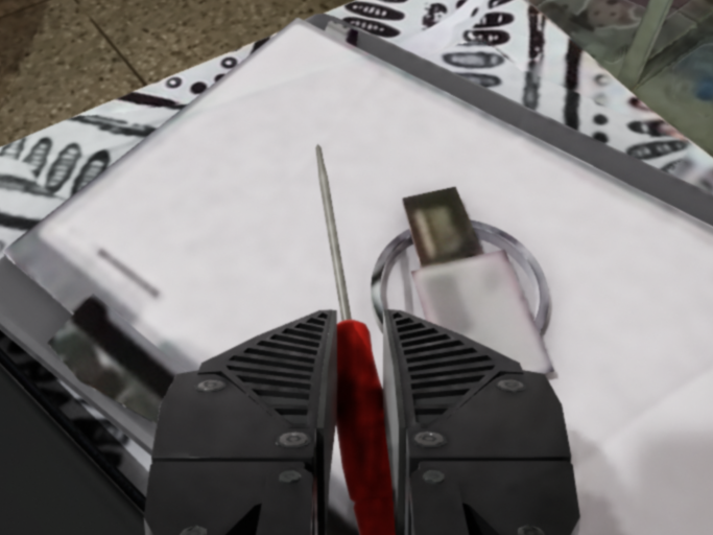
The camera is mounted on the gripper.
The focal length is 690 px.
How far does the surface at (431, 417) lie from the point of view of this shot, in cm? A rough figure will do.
Looks like 12 centimeters.
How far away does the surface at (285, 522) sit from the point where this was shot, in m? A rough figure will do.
I'd say 0.08 meters.
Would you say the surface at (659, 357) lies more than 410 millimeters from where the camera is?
no
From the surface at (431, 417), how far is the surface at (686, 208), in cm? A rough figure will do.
Around 22 centimeters, point to point.
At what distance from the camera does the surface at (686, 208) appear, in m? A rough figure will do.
Looks like 0.29 meters.
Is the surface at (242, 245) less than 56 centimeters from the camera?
yes
